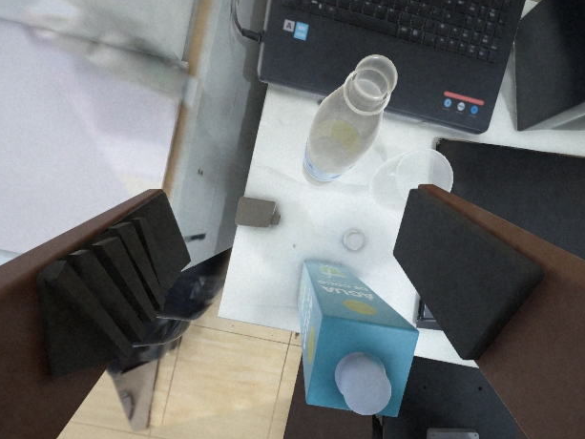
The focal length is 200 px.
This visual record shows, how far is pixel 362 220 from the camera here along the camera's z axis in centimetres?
35.5

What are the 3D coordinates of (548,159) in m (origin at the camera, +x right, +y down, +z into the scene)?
(0.445, -0.103, 0.345)

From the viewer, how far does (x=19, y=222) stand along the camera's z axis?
0.262 m

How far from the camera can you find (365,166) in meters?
0.355

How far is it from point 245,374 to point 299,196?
44.64 inches

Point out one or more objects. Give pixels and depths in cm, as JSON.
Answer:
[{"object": "teal coconut water carton", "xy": [325, 338], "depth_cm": 14.9}, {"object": "clear bottle", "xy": [355, 101], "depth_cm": 13.0}, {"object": "black laptop cable", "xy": [255, 37], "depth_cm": 31.7}, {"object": "small grey-brown block", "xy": [249, 213], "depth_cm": 33.3}]

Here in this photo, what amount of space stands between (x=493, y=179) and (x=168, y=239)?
482 mm

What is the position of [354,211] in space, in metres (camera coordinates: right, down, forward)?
(0.110, -0.014, 0.355)

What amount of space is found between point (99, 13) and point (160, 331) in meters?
1.021

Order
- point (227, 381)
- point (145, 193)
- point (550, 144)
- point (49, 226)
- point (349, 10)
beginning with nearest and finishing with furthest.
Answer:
point (145, 193) < point (49, 226) < point (349, 10) < point (550, 144) < point (227, 381)

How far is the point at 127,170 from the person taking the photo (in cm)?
26.4

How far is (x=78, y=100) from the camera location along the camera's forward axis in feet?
0.863

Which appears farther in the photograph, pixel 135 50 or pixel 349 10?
pixel 349 10

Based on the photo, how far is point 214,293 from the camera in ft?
2.967

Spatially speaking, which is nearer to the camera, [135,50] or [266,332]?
[135,50]

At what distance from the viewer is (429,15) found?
0.310 metres

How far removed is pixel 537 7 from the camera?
31.7cm

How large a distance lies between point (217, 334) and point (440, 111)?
48.69 inches
